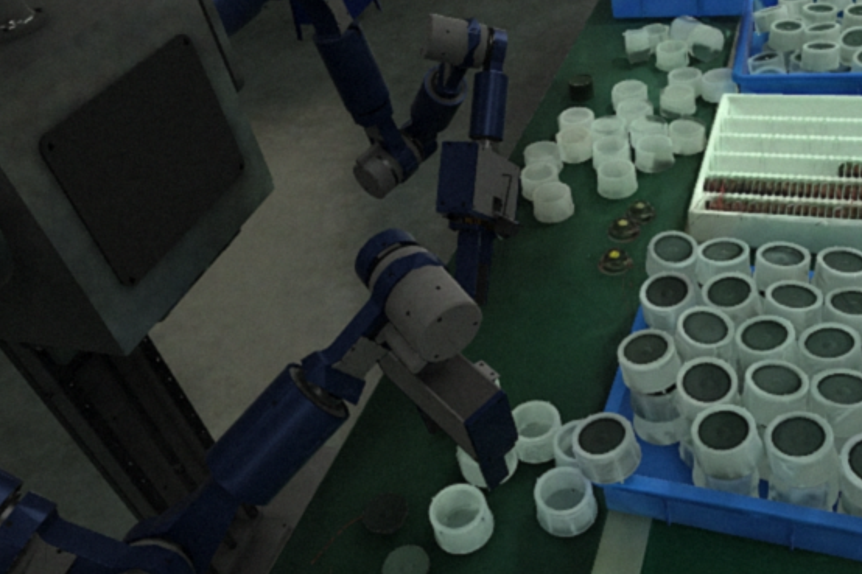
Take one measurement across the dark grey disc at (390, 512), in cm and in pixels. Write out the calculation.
Real span ≈ 5.3 cm
Endpoints: (362, 512), (407, 512)
Span in the image = 407 - 362 = 45 px
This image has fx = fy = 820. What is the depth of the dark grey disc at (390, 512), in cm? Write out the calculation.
Depth = focal length × real span / span in the image = 820 × 5.3 / 45 = 96.6 cm
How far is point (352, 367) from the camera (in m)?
0.600
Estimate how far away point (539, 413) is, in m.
1.001
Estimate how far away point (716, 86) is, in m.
1.509
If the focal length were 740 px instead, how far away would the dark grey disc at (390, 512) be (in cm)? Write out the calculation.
Depth = focal length × real span / span in the image = 740 × 5.3 / 45 = 87.2 cm
